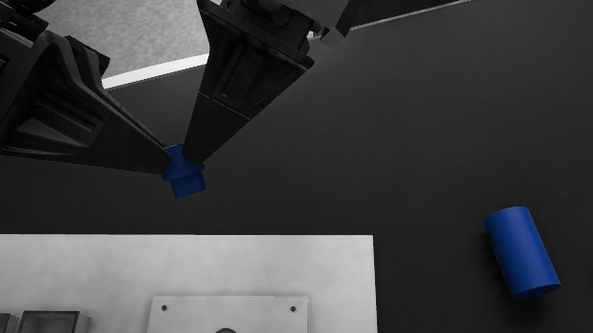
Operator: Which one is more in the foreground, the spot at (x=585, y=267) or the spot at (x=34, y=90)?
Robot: the spot at (x=34, y=90)
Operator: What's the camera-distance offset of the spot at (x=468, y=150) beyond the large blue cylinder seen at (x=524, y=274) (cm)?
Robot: about 8.2 centimetres
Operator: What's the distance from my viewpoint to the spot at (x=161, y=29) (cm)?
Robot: about 169.8 centimetres
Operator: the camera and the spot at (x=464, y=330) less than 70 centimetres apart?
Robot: yep
